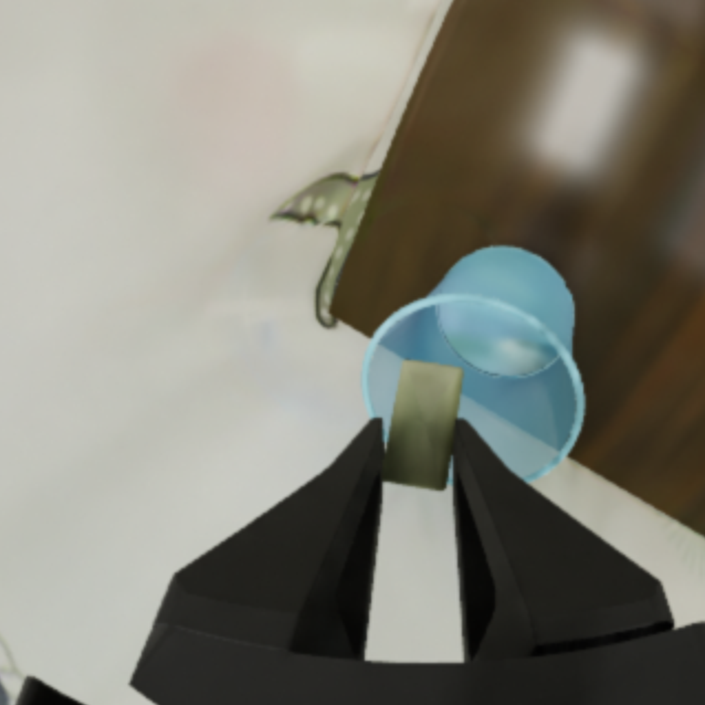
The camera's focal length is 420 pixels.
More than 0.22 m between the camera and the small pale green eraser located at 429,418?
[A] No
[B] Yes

A

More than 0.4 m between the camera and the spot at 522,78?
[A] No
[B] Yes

A

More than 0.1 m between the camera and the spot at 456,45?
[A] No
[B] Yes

B

